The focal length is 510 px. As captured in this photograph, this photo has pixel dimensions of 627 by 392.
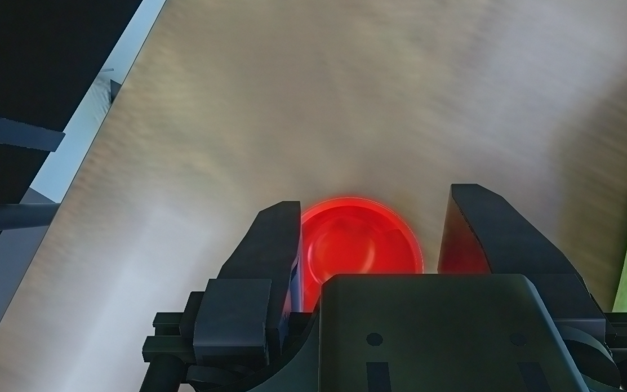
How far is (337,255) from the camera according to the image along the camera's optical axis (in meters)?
0.183

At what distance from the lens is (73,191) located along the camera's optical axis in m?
0.193

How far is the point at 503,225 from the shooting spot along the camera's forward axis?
11.4 centimetres

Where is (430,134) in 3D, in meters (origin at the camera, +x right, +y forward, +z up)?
(0.044, 0.189, 0.023)

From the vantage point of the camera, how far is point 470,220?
116 millimetres

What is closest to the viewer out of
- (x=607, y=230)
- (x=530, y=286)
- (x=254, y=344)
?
(x=530, y=286)

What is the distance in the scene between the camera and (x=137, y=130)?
0.631 ft

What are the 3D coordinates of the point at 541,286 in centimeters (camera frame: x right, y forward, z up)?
(4.3, 9.5, -1.7)

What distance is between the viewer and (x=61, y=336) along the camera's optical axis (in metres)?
0.193

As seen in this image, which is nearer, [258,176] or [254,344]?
[254,344]

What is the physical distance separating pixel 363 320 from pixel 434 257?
5.36 inches

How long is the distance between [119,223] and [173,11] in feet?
0.270

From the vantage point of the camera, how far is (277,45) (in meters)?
0.191

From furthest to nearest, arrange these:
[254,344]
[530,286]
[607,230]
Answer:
[607,230] → [254,344] → [530,286]

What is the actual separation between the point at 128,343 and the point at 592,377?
161 mm

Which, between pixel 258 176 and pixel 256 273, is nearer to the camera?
pixel 256 273

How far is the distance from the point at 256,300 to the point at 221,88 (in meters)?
0.116

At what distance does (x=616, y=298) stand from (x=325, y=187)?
0.352 ft

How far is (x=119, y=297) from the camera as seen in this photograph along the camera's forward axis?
0.631 feet

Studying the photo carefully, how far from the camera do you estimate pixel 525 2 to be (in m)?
0.188

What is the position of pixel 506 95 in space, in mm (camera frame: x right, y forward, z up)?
(73, 189, 38)
